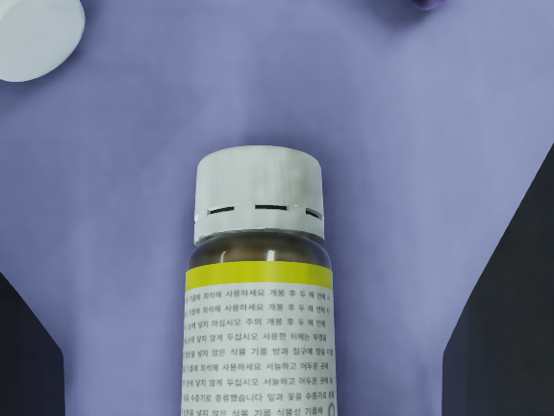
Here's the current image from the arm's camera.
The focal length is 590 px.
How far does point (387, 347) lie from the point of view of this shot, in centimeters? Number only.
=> 10.5
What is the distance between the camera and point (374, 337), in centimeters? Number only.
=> 10.6
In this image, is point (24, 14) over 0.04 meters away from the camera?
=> yep
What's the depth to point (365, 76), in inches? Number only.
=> 4.7
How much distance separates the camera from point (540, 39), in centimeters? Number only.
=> 12.1
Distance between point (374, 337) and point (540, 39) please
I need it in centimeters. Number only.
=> 7.0
